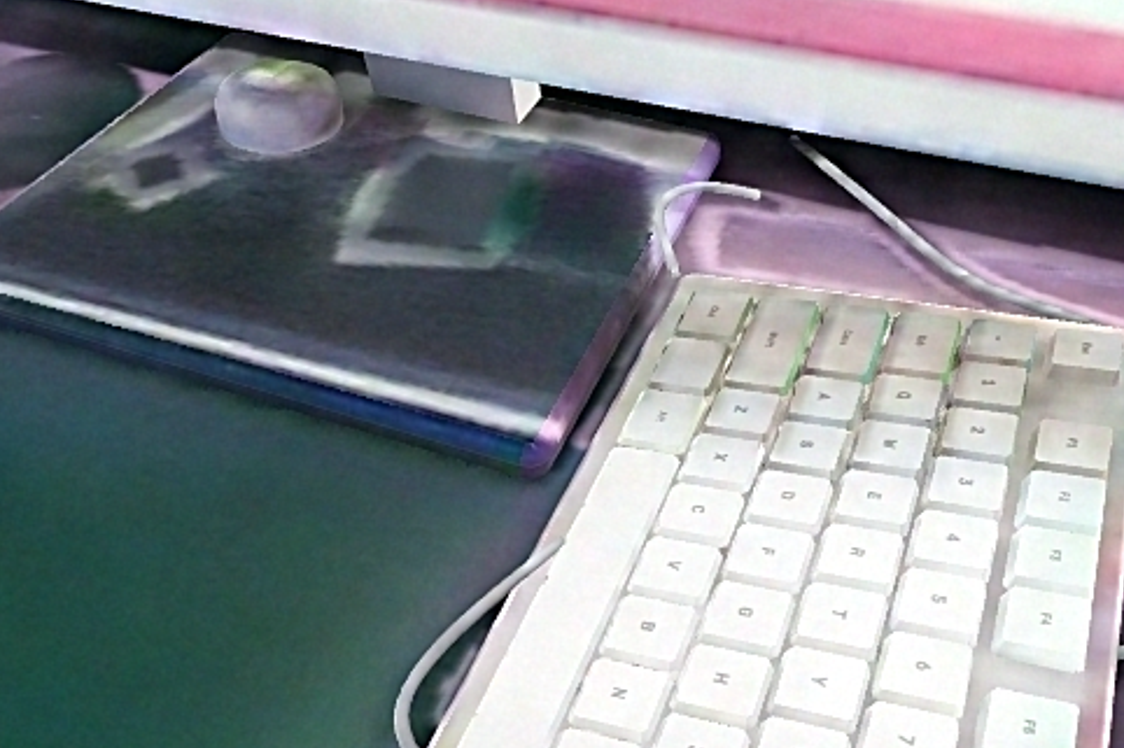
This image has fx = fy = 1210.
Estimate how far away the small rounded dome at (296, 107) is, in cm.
39.1
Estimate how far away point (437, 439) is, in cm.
31.2
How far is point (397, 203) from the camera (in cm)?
38.0
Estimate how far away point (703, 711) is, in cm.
24.6
